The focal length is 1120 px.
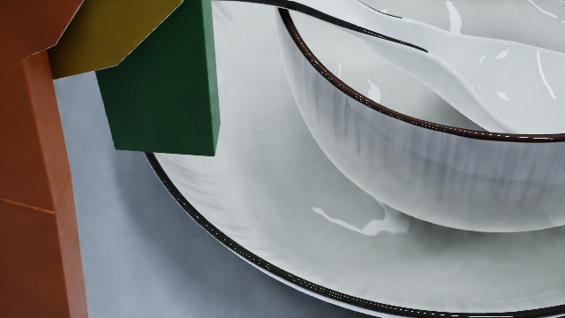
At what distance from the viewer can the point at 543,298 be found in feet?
0.932

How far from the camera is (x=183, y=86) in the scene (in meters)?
0.157

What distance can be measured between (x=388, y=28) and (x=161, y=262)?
9.0 centimetres

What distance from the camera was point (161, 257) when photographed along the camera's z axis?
31.3 cm

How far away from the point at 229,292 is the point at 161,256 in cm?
2.3

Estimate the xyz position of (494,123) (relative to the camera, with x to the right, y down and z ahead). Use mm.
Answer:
(55, -9, 289)

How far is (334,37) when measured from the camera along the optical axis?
323mm

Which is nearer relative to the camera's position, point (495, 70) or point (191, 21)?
point (191, 21)

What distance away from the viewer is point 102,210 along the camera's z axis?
324 millimetres

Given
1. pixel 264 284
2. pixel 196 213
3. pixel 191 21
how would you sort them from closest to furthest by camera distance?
pixel 191 21 → pixel 196 213 → pixel 264 284

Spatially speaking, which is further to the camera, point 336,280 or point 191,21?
point 336,280

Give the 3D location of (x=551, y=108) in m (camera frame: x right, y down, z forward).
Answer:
(0.076, -0.014, 0.315)

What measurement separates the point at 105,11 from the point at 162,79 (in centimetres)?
3.9

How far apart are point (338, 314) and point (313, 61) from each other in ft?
0.251

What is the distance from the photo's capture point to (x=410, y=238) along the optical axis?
30.5 centimetres

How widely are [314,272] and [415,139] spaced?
0.191 feet

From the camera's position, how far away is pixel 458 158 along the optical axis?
0.815 ft

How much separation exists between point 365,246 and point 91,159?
90 mm

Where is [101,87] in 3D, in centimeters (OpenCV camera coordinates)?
(-2.6, -1.0, 15.9)

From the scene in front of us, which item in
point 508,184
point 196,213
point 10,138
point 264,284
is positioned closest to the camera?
point 10,138

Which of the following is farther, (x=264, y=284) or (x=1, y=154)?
(x=264, y=284)

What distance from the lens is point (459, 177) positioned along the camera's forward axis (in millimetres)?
254

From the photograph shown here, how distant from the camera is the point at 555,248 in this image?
0.303m
